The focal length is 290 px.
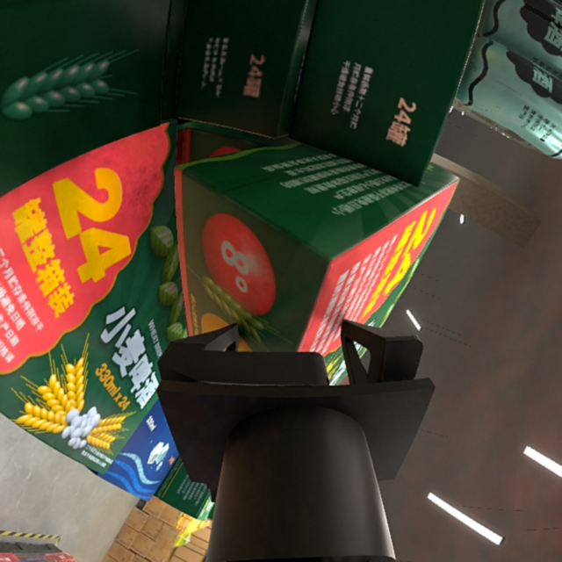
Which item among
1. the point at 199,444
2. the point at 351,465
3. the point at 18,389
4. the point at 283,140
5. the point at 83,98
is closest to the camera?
the point at 351,465

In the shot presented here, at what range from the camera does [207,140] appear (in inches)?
9.98

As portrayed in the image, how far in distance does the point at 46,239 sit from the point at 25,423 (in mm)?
169

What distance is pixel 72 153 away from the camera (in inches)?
5.80

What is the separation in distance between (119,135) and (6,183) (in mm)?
96

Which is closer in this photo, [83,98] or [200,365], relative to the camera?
[200,365]

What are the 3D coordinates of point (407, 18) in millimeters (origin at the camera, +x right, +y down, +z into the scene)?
(89, -185, 131)

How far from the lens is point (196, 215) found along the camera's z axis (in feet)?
0.562

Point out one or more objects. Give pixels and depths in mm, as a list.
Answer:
- dark green box [374,111]: 187 mm

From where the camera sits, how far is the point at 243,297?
17.3 centimetres

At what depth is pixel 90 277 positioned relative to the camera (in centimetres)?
21.5

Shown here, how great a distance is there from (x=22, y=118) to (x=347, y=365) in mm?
253

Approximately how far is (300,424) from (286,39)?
0.781 ft

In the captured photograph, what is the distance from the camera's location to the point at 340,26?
15.5 cm

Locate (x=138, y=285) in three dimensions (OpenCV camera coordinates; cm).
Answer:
(-15.5, 0.5, 29.0)

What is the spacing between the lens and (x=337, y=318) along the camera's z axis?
0.179 m

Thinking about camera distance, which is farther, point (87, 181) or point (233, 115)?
point (233, 115)

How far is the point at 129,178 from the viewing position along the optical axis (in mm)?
217
